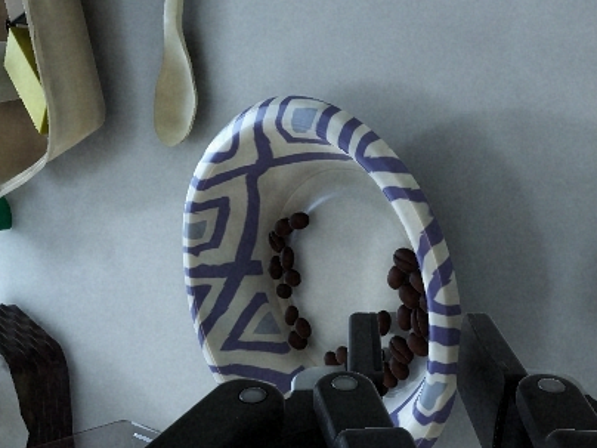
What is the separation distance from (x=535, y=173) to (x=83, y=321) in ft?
1.261

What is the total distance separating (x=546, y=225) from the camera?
202mm

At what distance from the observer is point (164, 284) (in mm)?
385

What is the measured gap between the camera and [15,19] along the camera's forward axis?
388mm

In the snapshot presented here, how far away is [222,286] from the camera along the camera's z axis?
295 millimetres

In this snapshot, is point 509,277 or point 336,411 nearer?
point 336,411

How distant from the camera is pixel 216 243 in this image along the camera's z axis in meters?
0.290

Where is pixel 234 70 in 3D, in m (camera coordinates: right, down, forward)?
(-0.030, -0.071, 0.304)

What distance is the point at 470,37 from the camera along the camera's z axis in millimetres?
212

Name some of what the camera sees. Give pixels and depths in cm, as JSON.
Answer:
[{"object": "spoon", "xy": [167, 102], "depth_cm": 34.0}, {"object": "lined basket", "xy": [22, 394], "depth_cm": 49.9}]

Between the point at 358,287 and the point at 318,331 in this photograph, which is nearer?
the point at 358,287

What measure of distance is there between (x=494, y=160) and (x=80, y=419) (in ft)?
1.466

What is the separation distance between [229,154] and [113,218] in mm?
188

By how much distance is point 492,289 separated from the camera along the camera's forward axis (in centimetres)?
21.9

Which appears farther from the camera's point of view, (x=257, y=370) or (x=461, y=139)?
(x=257, y=370)

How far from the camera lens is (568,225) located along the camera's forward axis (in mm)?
197

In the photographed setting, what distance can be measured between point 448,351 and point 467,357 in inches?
1.43

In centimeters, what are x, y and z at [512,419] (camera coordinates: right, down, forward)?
(4.3, 3.9, 12.5)
